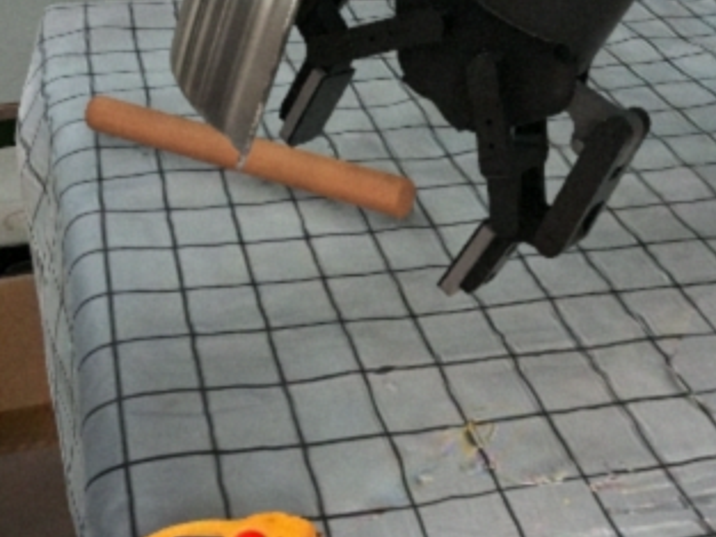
I want the one farther from the camera, the wooden stick at <209, 140> or the bowl at <220, 85>. the wooden stick
Who is nearer to the camera, the surface at <234, 533> or the surface at <669, 389>? the surface at <234, 533>
Estimate the real-world distance between the bowl at <220, 85> and the surface at <669, 389>. A rough figure will do. about 26 centimetres
The surface at <396, 101> further away than the surface at <426, 453>? Answer yes or no. yes
What depth does the camera see the surface at <378, 353> at? A rough figure will do. about 58 centimetres
Could you estimate how far the surface at <396, 183> is from the camera? A rough figure will do. about 70 centimetres
Would the surface at <120, 19> be more than 40 centimetres from the camera in this shot? Answer yes or no. yes
Between the wooden stick at <209, 140> and the surface at <378, 353>, what's the distance? A rough figure will do. about 24 centimetres
